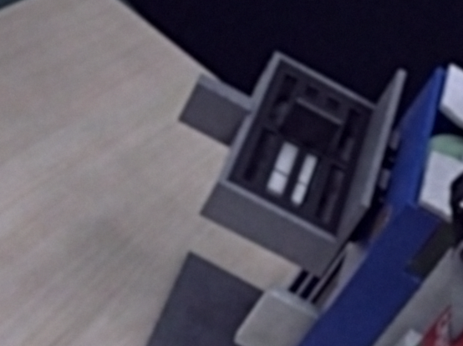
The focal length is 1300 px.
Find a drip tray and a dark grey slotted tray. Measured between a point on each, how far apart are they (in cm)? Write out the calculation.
Drip tray: at (303, 246), depth ~ 66.3 cm
Dark grey slotted tray: at (307, 116), depth ~ 69.2 cm
Gap in the image plane ~ 7.1 cm
Depth gap = 69.2 - 66.3 = 2.9 cm
Total distance = sqrt(gap in the image plane**2 + depth gap**2) = sqrt(7.1**2 + 2.9**2) = 7.7 cm
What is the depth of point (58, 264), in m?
0.80
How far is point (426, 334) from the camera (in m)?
0.66
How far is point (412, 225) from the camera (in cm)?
64.3
